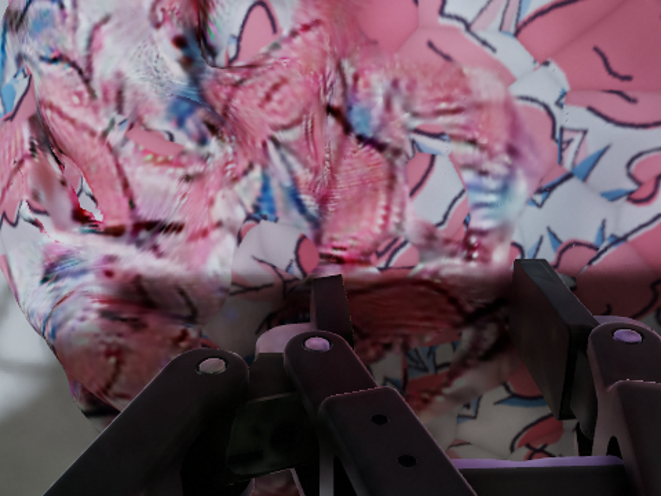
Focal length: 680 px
Input: Please report the distance between the lens and the spot at x=591, y=53.
Output: roughly 0.149 m
Input: Could you estimate how far the spot at x=225, y=177 is from the camera?
Output: roughly 0.158 m
Input: The spot at x=243, y=127 is how far from the spot at x=554, y=48?
Output: roughly 0.071 m
Input: Is the spot at x=412, y=291 less than 0.4 m out from the lens? Answer yes or no.
Output: yes
Input: So how far away from us is the spot at x=660, y=33 in this picture?
Output: roughly 0.149 m
